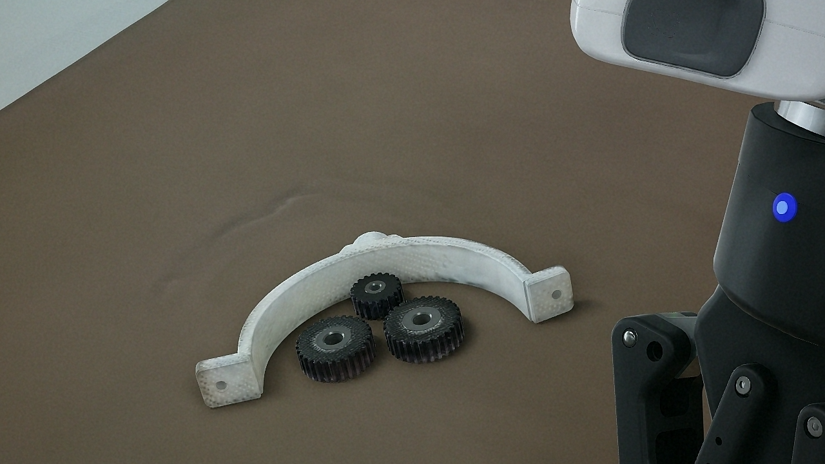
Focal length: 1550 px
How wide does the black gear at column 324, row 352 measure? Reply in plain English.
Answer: That'd be about 32 millimeters.
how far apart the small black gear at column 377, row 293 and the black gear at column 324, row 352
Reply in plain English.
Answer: ~42 millimeters
